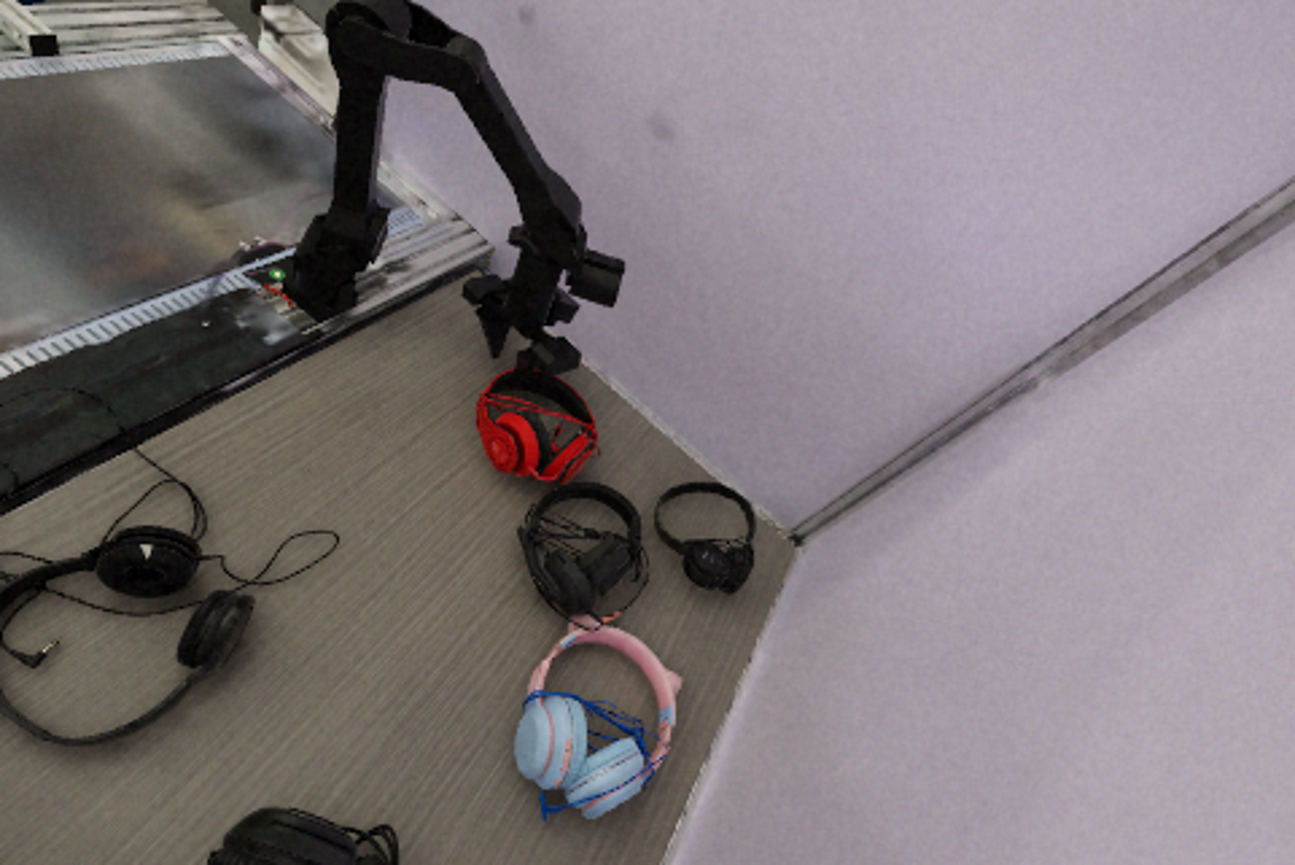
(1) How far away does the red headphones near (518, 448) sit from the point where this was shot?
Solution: 819 mm.
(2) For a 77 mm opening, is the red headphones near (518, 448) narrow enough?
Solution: No.
